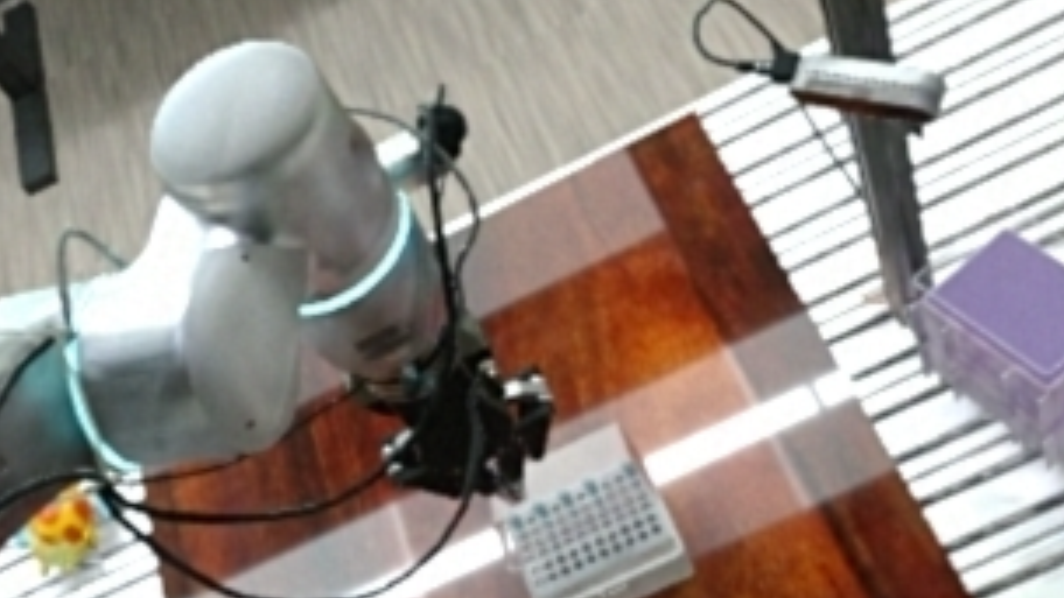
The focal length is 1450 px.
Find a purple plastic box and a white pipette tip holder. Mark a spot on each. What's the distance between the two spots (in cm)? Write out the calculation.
Purple plastic box: at (1041, 358), depth: about 94.9 cm
White pipette tip holder: at (603, 501), depth: about 104.1 cm
Difference across the image: about 29.3 cm
Depth difference = 104.1 - 94.9 = 9.2 cm
Total distance = sqrt(difference across the image^2 + depth difference^2) = sqrt(29.3^2 + 9.2^2) = 30.7 cm
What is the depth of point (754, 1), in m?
2.438
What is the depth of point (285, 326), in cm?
73.4
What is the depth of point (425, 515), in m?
1.225
